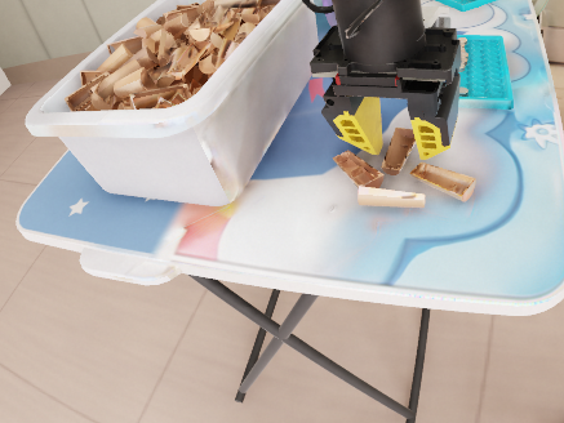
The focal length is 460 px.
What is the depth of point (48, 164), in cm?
154.7
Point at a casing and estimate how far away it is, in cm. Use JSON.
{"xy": [402, 197], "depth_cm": 31.8}
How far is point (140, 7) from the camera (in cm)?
170.4
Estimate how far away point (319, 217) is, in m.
0.340
